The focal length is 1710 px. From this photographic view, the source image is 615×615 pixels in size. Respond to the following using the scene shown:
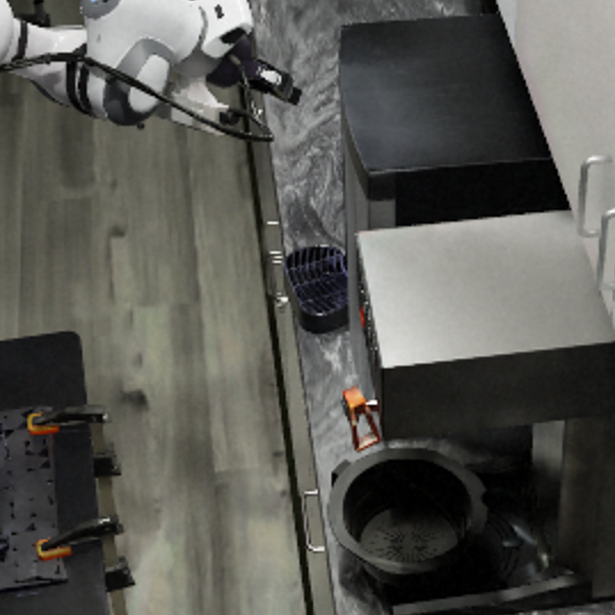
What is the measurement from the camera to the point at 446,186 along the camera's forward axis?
6.710 feet

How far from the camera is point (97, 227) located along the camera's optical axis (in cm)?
383.4

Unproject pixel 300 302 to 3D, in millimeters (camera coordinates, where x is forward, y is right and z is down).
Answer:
(2405, -9, -7)

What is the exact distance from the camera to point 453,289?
182.8cm

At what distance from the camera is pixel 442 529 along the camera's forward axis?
2134 millimetres

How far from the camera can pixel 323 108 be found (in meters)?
2.80

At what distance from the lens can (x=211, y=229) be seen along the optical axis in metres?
3.81

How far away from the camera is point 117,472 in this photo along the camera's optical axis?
95.65 inches

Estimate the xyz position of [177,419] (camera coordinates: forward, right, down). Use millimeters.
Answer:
(3411, -254, 218)

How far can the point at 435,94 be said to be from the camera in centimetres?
213.1

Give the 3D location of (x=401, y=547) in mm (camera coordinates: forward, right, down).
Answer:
(2119, 116, 293)

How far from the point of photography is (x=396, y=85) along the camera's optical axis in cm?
214.7
